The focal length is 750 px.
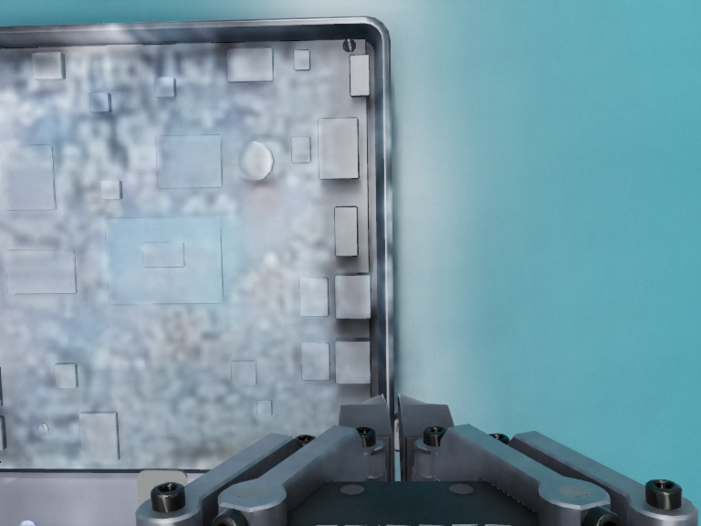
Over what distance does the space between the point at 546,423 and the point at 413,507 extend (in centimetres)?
12.9

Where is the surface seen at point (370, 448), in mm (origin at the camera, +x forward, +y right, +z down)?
(159, 4, 40)

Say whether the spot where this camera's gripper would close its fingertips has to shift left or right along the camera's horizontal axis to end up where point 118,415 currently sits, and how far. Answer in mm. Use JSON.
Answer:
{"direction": "left", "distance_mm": 85}

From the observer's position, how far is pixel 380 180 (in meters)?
0.22

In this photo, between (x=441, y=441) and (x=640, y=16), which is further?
(x=640, y=16)

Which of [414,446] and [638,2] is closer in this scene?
[414,446]

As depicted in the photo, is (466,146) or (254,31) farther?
(466,146)

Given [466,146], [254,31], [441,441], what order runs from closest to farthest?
1. [441,441]
2. [254,31]
3. [466,146]

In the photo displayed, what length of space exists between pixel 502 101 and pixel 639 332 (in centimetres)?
8.7

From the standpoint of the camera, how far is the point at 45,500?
0.24m

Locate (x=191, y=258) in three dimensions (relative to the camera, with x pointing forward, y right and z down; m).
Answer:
(0.229, -0.049, -0.001)

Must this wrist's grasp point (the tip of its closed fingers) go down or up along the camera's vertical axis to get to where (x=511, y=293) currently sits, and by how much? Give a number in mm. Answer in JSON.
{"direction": "up", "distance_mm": 32}

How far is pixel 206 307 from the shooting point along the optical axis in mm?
231

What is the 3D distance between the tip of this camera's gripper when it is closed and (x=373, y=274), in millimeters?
39

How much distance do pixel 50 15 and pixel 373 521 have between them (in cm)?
19.1

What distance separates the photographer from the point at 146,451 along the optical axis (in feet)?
0.78

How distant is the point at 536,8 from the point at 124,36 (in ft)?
0.41

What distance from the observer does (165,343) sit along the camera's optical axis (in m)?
0.23

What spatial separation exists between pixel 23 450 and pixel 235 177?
112mm

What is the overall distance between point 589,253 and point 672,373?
0.05 metres

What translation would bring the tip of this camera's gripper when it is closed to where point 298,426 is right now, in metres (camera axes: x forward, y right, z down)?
(0.001, -0.028, 0.009)

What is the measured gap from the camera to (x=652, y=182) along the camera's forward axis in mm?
237

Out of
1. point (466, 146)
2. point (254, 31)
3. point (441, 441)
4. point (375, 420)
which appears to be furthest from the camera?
point (466, 146)

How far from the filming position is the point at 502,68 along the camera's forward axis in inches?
9.20

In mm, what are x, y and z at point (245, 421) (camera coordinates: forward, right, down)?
(235, -33, 50)

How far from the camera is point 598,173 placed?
0.24 m

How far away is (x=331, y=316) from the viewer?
230mm
